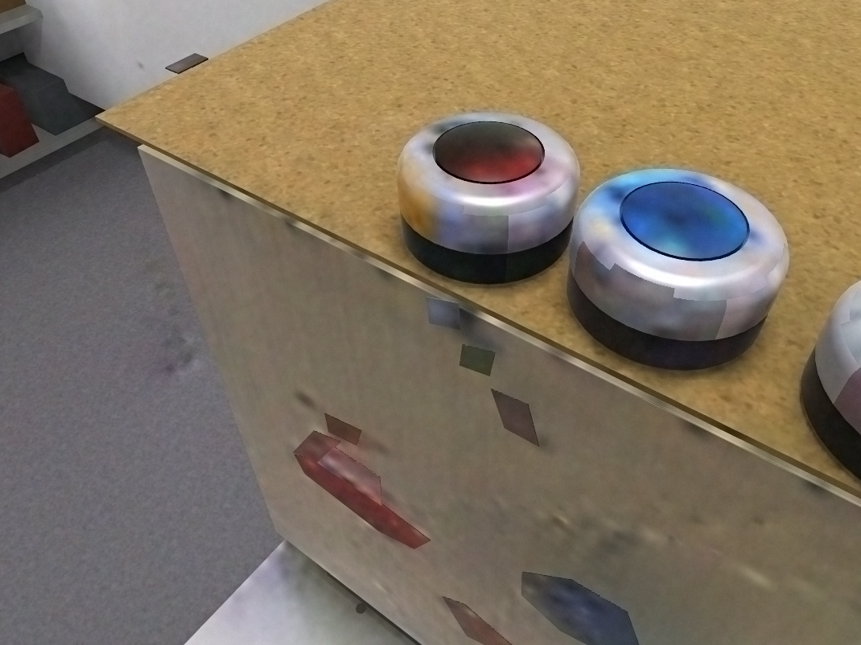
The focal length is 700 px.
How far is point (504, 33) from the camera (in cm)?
43.5
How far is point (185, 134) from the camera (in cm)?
35.3
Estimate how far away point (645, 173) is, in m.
0.257
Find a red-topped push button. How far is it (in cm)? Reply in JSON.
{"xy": [430, 203], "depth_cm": 25.3}
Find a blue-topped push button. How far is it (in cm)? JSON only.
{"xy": [706, 327], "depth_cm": 22.0}
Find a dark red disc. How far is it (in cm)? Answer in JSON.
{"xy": [472, 149], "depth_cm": 26.5}
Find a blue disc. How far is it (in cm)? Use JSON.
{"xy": [721, 231], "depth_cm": 22.8}
